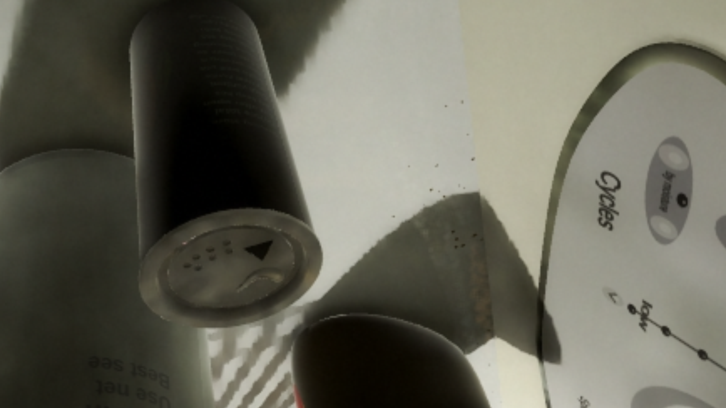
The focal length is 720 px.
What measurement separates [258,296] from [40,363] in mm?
59

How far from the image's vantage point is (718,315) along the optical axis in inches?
9.18

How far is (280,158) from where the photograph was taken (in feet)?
0.551

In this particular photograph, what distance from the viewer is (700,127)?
0.622 feet

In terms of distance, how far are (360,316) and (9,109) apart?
18.1 centimetres

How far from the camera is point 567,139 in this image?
0.232 metres

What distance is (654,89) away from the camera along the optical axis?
192 mm

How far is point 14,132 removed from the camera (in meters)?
0.224

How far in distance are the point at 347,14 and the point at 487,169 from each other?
92 mm

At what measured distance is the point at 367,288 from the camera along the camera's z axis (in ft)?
1.084

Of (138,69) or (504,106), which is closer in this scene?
(138,69)

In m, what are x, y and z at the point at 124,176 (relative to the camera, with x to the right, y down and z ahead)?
(-0.079, -0.009, 0.230)

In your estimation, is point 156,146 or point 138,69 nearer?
point 156,146

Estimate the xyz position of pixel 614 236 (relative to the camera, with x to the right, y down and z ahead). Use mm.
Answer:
(80, 10, 247)

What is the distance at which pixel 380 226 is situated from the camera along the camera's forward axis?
11.86 inches

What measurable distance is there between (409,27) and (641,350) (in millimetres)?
146

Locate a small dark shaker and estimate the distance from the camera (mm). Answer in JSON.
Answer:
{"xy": [198, 168], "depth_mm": 155}
